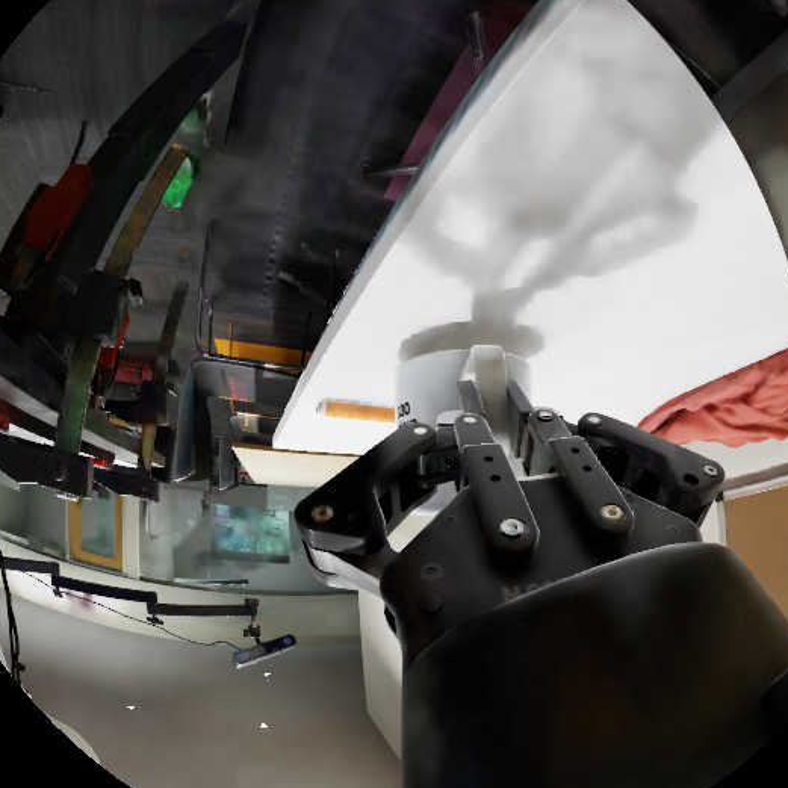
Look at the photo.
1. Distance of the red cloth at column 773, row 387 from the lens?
27.0 cm.
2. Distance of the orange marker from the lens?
33.4 cm.
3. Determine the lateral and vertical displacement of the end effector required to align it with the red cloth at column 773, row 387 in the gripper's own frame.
38.5 cm to the right / 4.6 cm down.
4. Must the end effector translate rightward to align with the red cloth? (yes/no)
Yes.
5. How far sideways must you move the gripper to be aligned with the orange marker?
11.9 cm to the left.
